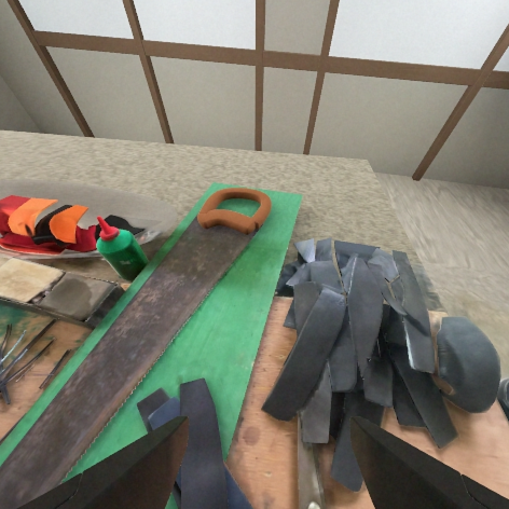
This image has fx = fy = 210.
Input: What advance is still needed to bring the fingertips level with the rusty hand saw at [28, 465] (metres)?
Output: 0.137 metres
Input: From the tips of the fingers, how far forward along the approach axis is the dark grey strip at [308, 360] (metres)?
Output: 0.165 metres
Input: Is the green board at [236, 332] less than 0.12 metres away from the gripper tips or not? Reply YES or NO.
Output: NO
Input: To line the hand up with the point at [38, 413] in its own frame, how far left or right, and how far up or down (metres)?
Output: 0.250 metres left, 0.082 metres down
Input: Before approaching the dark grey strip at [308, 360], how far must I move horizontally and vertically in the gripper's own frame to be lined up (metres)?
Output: 0.048 metres right, 0.030 metres down
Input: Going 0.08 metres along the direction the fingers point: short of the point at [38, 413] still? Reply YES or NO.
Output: YES
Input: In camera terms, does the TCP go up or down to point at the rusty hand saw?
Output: down
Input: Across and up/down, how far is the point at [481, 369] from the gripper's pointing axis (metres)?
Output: 0.244 metres right, 0.038 metres down
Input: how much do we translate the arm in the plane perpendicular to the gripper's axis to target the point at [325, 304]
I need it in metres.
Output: 0.075 metres right, 0.032 metres up
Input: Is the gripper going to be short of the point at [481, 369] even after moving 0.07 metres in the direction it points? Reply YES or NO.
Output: YES
